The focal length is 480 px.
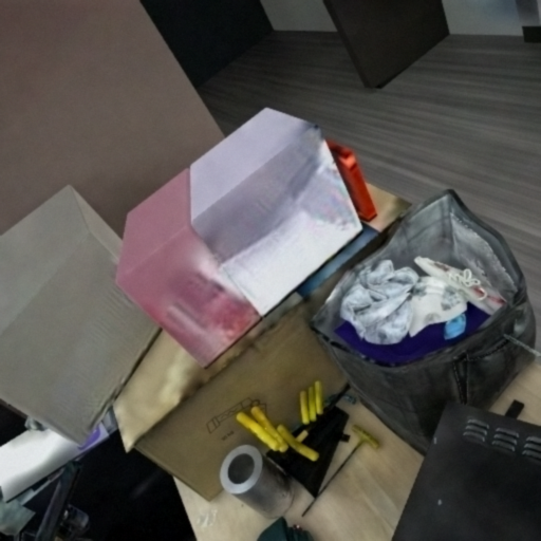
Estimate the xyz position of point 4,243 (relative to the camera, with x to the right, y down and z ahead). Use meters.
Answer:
(-0.653, -0.066, 1.188)

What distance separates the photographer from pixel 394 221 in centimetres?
103.5

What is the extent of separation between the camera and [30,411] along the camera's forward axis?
92.3 cm

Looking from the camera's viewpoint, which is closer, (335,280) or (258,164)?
(258,164)

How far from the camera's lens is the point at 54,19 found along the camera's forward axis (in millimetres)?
1190

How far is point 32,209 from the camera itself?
4.409 ft

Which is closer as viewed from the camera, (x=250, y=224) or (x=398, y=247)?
(x=250, y=224)

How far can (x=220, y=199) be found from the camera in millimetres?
828

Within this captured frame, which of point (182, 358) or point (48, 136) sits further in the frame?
point (48, 136)

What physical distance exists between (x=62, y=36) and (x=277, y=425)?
1097 mm

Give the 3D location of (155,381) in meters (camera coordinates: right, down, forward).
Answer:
(-0.246, 0.239, 1.037)

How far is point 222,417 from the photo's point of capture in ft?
3.44

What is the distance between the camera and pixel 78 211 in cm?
109.4

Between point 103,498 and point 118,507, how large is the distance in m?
0.13

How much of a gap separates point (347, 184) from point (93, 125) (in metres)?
0.76

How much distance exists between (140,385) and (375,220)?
0.62 metres

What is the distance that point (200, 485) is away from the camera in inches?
43.94
